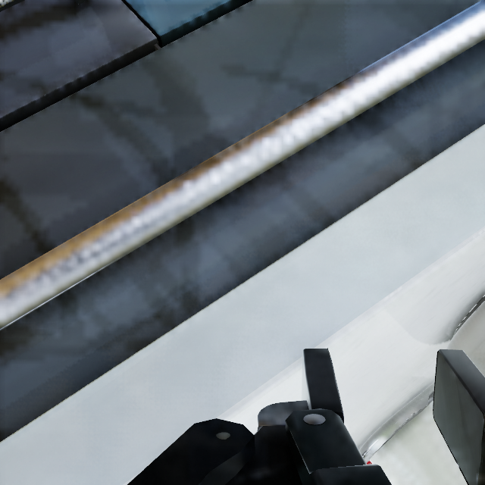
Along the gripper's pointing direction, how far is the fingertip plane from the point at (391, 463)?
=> 266 mm.
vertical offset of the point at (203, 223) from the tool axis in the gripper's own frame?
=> 28 mm up.
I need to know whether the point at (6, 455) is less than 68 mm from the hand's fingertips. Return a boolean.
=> False
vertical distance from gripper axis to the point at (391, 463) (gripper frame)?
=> 199 mm down.
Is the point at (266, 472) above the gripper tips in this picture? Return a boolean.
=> False.
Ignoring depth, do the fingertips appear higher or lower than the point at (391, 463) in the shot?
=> Higher.
